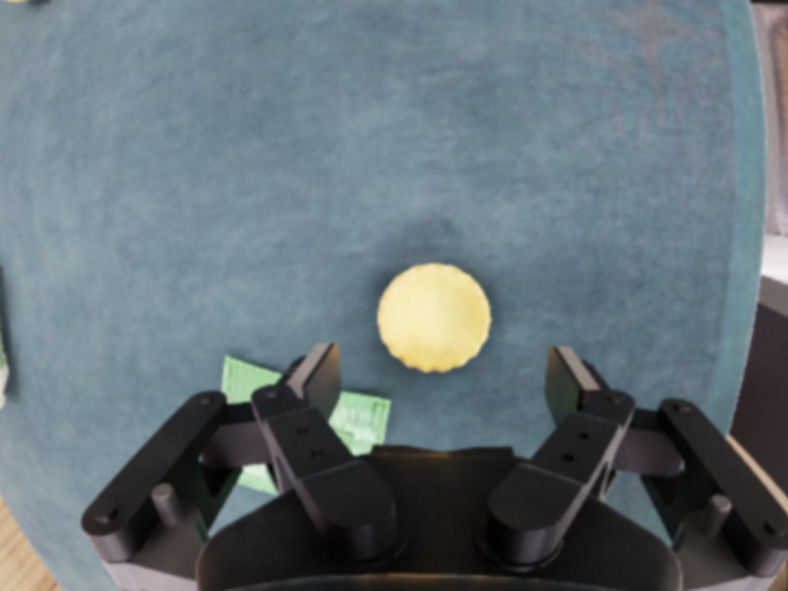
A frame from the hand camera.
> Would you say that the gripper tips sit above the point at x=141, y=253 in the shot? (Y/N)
N
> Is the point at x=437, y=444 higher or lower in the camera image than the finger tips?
lower
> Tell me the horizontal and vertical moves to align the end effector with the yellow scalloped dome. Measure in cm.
1.2 cm left, 0.3 cm up
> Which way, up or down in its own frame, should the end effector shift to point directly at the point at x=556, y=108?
up
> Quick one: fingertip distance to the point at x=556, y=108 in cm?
12.3 cm
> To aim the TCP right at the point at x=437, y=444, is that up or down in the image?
down
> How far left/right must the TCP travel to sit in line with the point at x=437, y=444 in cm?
0.2 cm left
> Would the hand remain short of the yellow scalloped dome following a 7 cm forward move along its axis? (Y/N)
N
